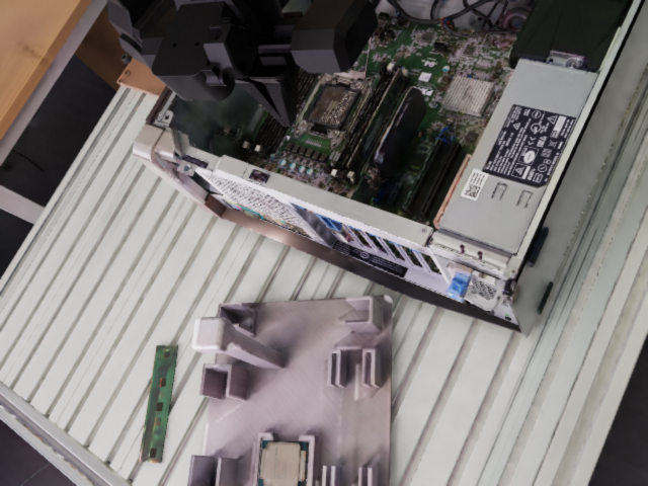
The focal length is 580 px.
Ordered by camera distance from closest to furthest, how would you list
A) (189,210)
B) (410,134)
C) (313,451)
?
(313,451) → (410,134) → (189,210)

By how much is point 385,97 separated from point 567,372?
0.348 meters

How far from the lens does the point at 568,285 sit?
1.874 ft

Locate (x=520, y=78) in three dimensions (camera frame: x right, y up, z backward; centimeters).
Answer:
(16.1, 13.4, -47.7)

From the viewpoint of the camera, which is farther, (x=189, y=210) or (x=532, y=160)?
(x=189, y=210)

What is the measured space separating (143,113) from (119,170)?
3.68 inches

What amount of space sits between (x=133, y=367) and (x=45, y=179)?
1.679 metres

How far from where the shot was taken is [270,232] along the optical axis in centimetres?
69.7

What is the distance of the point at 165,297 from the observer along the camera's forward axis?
0.742 metres

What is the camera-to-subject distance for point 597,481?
1.195 meters

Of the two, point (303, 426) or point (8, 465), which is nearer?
point (303, 426)

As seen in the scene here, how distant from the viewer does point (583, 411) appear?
53.7cm

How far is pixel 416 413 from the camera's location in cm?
57.9

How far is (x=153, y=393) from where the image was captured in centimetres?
69.4

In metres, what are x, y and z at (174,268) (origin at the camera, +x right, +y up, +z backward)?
(-0.193, -0.033, -0.753)

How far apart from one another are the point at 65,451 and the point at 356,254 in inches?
17.28

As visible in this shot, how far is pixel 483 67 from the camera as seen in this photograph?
66.9 centimetres
